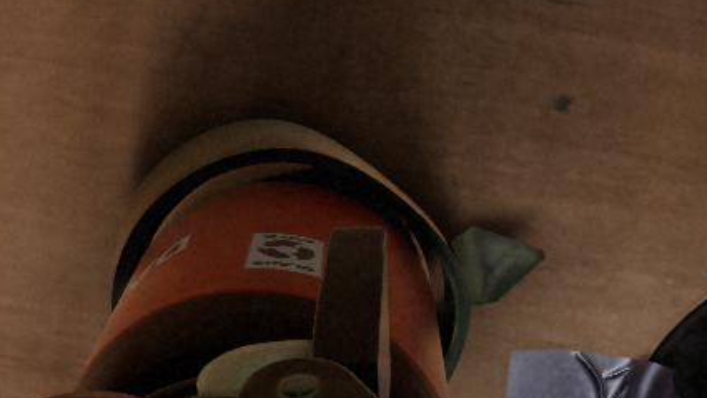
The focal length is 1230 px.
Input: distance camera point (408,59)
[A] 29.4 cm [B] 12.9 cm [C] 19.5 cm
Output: A
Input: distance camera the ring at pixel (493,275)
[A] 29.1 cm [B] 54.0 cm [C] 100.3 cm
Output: A
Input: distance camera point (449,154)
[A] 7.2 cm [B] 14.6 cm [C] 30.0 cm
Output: C
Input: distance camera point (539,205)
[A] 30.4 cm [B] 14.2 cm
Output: A
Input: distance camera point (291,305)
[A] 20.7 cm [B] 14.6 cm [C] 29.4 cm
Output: A
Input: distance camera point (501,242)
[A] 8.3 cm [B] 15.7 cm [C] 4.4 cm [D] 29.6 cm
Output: D
